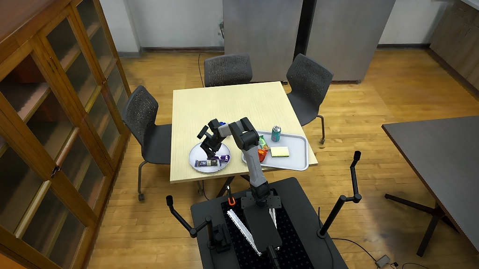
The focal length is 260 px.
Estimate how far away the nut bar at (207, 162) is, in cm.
160.0
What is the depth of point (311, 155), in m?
1.67
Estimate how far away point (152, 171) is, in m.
2.44
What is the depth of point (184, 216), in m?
2.13
